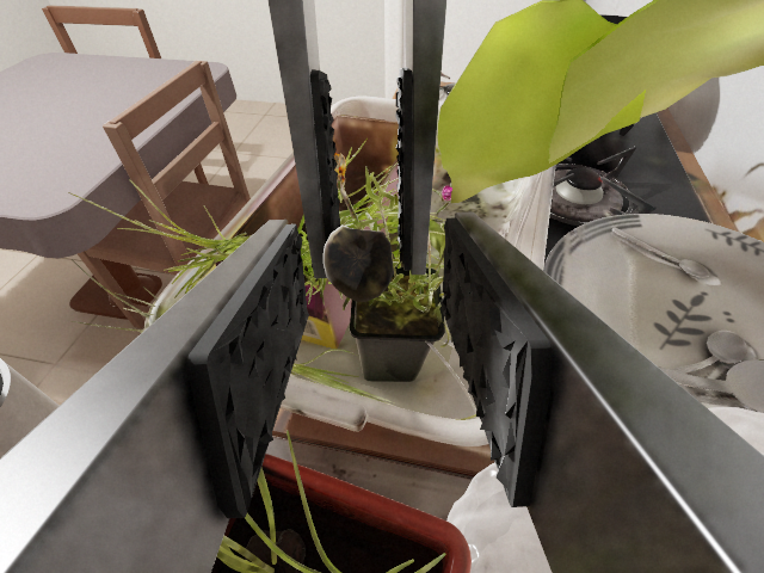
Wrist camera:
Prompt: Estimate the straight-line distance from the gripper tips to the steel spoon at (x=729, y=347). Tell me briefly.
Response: The steel spoon at (x=729, y=347) is 39.1 cm away.

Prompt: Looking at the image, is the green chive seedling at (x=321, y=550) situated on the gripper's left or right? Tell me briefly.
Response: Left, judging by the image.

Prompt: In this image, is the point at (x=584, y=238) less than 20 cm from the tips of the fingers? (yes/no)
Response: no

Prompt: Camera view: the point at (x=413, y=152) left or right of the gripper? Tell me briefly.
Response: Right, no doubt.

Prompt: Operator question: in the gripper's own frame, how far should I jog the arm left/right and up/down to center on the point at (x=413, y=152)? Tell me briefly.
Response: Move the gripper 1.0 cm right and 2.2 cm up.

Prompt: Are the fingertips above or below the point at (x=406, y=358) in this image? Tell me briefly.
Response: In the image, the fingertips are above the point at (x=406, y=358).

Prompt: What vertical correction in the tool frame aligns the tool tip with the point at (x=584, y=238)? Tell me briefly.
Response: Go 8.9 cm down.

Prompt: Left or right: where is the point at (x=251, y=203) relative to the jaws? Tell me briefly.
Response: For the point at (x=251, y=203), it's left.

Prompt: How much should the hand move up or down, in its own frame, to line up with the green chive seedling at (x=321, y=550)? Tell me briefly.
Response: Moving 14.6 cm down aligns it.

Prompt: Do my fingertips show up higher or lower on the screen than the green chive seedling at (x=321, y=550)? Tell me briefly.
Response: In the image, the fingertips appear higher than the green chive seedling at (x=321, y=550).

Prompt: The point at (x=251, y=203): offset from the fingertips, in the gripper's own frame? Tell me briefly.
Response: Move 11.6 cm left, 5.0 cm down and 31.0 cm forward.

